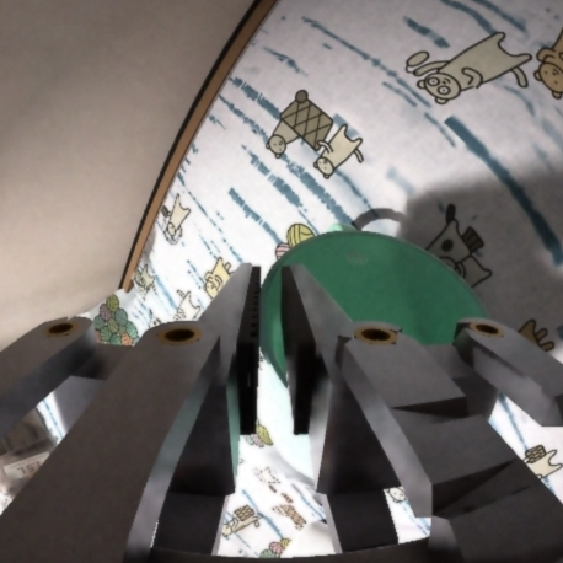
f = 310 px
- measured depth of the point at 116,370: 1 inch
- the point at 312,282 distance from lens: 3 inches
- est. distance the point at 43,507 to the point at 532,347: 2 inches
- nearer item, the point at 532,347 vs the point at 43,507: the point at 43,507
- closer one (the point at 418,542, the point at 203,116): the point at 418,542
